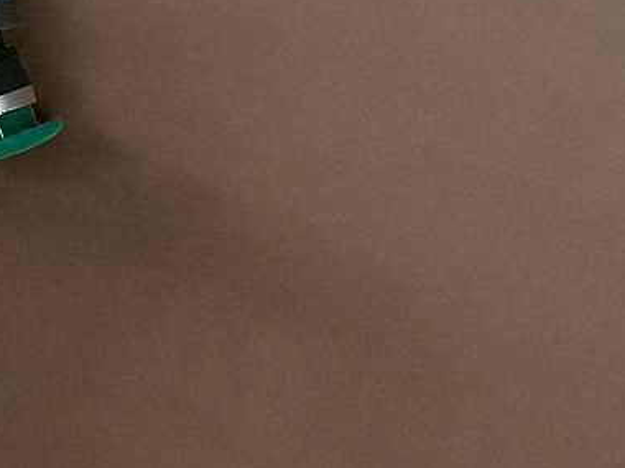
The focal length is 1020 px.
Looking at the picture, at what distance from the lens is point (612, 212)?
0.37 m

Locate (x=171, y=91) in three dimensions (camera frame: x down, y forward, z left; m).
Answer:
(-0.049, 0.352, 0.049)

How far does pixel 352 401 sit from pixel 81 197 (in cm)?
12.8

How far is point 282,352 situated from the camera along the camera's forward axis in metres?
0.38

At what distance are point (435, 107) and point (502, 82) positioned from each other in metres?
0.02

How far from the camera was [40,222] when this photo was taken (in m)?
0.36

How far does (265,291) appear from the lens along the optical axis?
375mm

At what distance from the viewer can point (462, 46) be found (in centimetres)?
35.2

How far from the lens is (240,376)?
384mm

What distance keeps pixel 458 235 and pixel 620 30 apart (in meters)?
0.09

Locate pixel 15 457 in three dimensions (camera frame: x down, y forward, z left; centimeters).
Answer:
(8.8, 39.1, 11.7)

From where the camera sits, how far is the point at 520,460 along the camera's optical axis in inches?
15.71

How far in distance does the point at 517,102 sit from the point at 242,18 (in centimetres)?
9.9

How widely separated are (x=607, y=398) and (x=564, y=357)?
0.03m

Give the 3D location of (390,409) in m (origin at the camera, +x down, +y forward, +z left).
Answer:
(0.068, 0.391, -0.030)

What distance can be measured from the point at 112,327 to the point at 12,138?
0.09m

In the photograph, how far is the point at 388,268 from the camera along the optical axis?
374mm

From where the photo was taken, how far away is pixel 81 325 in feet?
1.23
